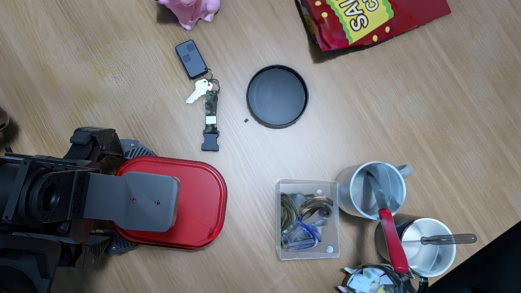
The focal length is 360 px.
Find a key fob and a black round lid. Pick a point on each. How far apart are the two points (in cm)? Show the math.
Key fob: at (187, 51), depth ≈ 58.0 cm
Black round lid: at (285, 101), depth ≈ 58.9 cm
Difference in the image plane ≈ 17.4 cm
Depth difference = 58.9 - 58.0 = 0.9 cm
Straight-line distance = √(difference in the image plane² + depth difference²) = √(17.4² + 0.9²) = 17.4 cm
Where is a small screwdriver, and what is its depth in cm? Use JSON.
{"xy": [457, 237], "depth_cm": 46.8}
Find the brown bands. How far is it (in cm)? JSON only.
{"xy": [289, 212], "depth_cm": 55.3}
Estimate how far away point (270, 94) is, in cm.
58.9
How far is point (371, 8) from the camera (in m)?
0.577
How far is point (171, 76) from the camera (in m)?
0.587
